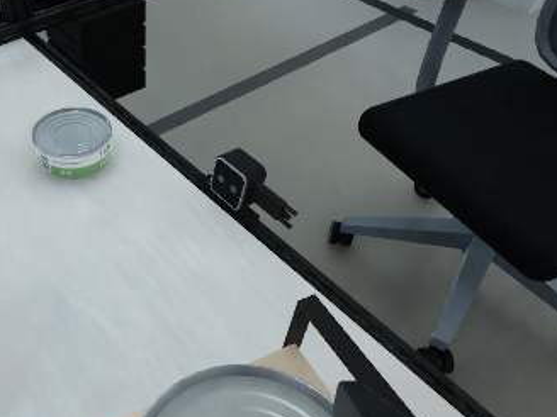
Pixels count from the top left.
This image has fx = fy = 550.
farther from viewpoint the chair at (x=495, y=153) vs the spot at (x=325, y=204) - The spot at (x=325, y=204)
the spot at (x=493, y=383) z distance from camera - 4.7 ft
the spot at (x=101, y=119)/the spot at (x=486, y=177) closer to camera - The spot at (x=101, y=119)
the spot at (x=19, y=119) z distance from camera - 2.0 ft
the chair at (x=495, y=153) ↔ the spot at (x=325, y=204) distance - 2.0 ft
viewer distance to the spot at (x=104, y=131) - 1.9 ft
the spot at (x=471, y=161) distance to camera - 4.0 ft
